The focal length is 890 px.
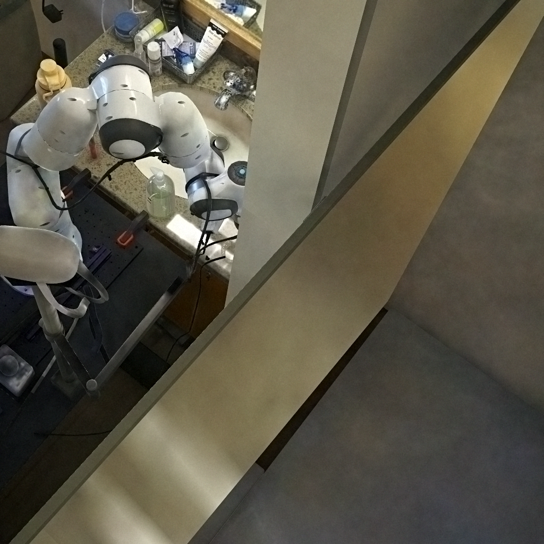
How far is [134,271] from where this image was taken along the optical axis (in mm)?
2309

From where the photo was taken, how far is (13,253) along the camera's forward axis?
57.61 inches

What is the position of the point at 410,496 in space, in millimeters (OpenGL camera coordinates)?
(453, -732, -2902)

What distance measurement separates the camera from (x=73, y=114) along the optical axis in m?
1.715

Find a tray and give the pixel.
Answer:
(188,80)

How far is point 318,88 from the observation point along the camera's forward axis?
109.5cm

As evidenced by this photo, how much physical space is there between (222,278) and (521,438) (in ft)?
4.308

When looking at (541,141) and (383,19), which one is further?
(541,141)

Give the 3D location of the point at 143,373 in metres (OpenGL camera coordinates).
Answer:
(-0.424, -0.334, -2.939)

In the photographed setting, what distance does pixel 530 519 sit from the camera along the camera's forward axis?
290.3 cm

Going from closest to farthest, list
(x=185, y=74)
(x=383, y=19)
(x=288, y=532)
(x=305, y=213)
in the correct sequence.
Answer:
(x=383, y=19)
(x=305, y=213)
(x=185, y=74)
(x=288, y=532)

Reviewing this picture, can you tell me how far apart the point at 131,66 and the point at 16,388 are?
811mm

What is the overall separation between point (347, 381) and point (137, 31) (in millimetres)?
1338

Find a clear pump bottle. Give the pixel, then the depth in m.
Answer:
[159, 181], 2.240 m

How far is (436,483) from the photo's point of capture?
9.602ft

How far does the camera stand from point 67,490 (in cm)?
101.2

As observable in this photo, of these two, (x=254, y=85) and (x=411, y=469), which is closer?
(x=254, y=85)

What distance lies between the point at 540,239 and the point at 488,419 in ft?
3.000

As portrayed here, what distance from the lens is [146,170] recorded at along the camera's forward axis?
253.5 cm
